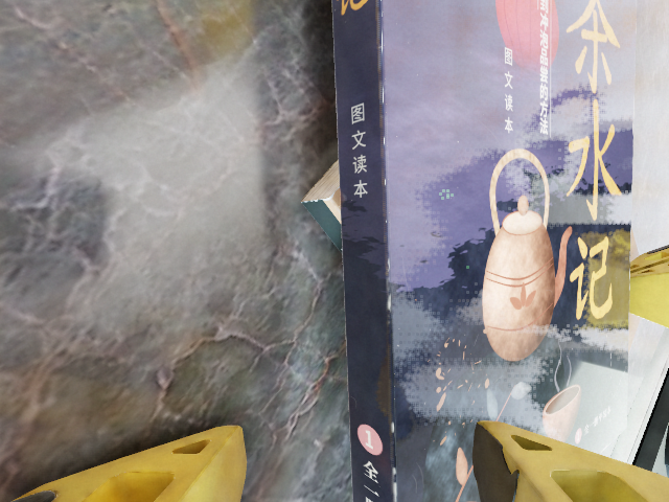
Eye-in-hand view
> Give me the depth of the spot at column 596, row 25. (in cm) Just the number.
14.1
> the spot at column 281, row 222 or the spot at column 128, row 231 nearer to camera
spot at column 128, row 231
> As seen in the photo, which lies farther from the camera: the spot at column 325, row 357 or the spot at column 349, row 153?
spot at column 325, row 357
